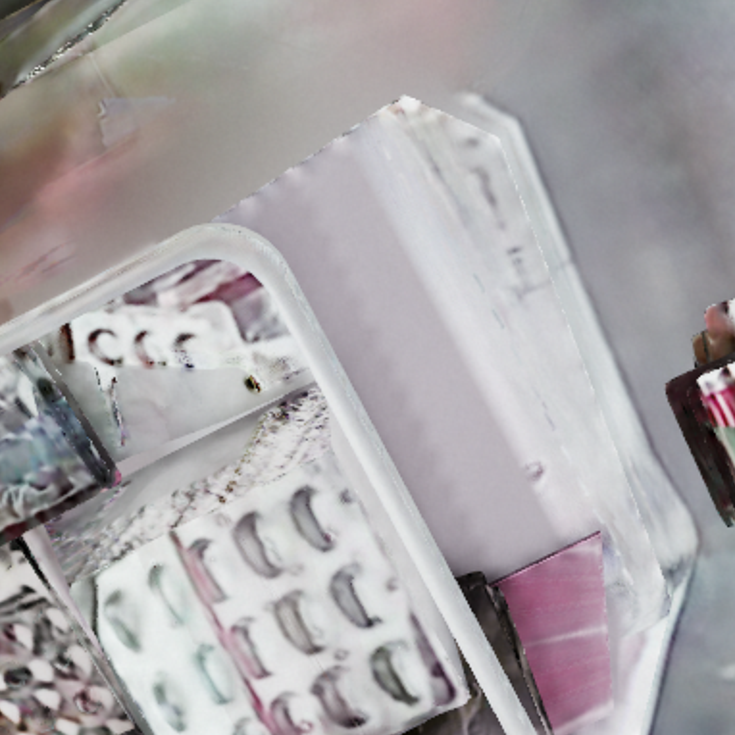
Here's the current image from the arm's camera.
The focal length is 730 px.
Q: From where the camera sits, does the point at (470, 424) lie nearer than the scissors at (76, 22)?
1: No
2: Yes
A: 1
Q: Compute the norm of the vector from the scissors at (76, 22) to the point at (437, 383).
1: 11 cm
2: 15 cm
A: 2
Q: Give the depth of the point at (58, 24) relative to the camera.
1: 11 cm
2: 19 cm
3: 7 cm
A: 2
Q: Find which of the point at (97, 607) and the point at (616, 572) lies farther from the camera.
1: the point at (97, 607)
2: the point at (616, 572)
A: 2
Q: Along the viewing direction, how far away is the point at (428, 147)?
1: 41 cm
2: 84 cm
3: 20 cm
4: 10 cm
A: 3
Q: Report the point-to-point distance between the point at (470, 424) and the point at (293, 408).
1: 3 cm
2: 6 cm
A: 2
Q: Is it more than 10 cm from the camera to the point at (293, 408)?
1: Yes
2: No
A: 1
